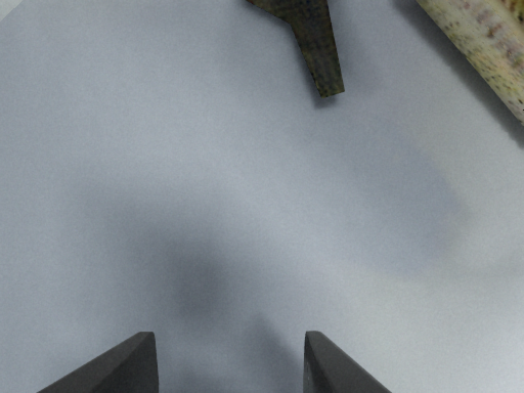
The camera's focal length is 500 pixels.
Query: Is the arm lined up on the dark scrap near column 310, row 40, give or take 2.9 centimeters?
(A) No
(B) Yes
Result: A
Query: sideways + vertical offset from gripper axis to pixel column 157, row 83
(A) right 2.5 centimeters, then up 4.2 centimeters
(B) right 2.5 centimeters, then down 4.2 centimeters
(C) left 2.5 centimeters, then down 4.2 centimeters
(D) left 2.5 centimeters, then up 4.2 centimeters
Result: D
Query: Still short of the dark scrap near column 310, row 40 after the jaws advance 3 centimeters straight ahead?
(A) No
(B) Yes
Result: B
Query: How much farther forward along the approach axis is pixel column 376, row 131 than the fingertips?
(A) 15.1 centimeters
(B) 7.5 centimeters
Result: B
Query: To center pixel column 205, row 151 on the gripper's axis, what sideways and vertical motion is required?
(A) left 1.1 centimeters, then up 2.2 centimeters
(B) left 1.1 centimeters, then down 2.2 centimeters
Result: A
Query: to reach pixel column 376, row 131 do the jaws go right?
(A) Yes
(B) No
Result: A
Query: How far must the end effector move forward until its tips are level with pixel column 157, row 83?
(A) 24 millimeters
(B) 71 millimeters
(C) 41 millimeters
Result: B
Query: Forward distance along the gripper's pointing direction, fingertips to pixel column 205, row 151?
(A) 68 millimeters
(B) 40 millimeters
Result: A
